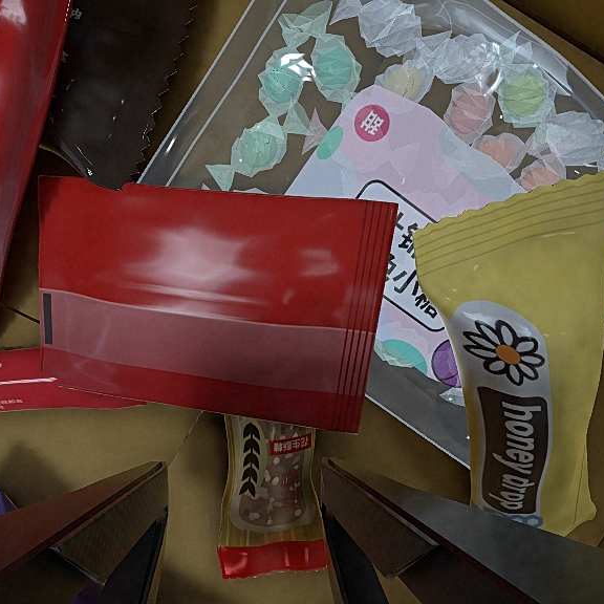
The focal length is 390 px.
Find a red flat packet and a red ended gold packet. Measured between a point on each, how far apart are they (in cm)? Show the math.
Red flat packet: pixel (128, 276), depth ≈ 9.1 cm
Red ended gold packet: pixel (279, 462), depth ≈ 9.8 cm
Offset across the image ≈ 5.9 cm
Depth offset = 9.8 - 9.1 = 0.7 cm
Straight-line distance = sqrt(offset across the image^2 + depth offset^2) = sqrt(5.9^2 + 0.7^2) = 5.9 cm
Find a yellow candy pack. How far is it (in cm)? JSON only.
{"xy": [524, 444], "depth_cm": 8.1}
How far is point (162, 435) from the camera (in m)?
0.115
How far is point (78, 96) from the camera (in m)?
0.085
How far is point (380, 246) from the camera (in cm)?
8.2
